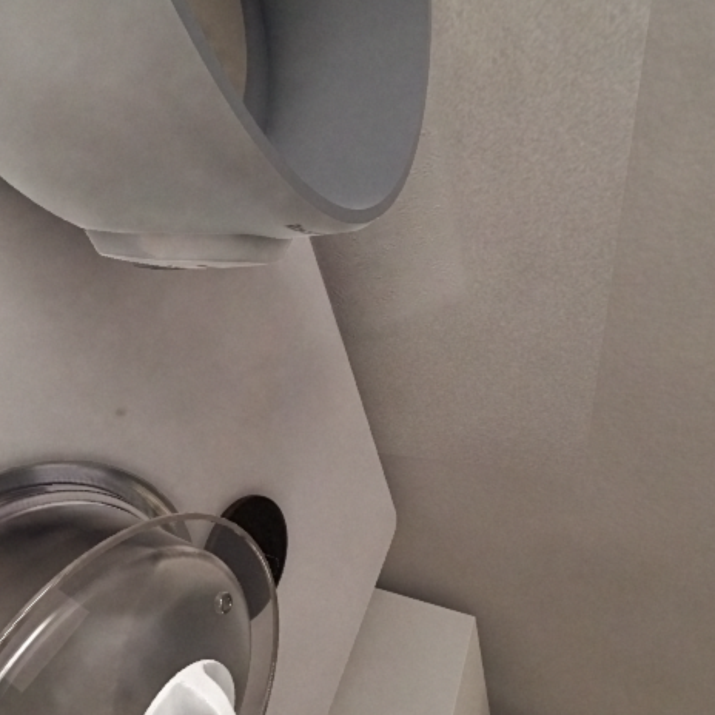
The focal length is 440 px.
- What's the z-distance of pixel (540, 208) from the camera (centimetres)?
- 40.8 centimeters.
- What's the z-distance of pixel (555, 433) from the camera (centimetres)?
- 53.7 centimeters.
- What's the 3D distance pixel (501, 382) to pixel (535, 586) (centimetres)?
- 44.8 centimeters.
